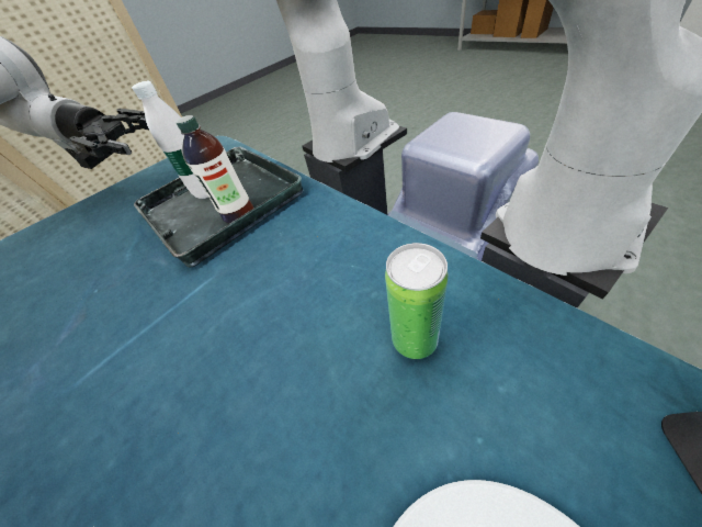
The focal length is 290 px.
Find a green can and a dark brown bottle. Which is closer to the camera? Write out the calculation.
Green can: at (426, 270), depth ≈ 25.8 cm
Dark brown bottle: at (199, 155), depth ≈ 47.5 cm
Depths: 25.8 < 47.5
Closer to the camera: green can
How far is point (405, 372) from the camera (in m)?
0.34
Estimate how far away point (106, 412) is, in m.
0.37
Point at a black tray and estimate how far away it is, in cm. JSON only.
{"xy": [187, 222], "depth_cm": 61.2}
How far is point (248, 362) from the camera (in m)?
0.38
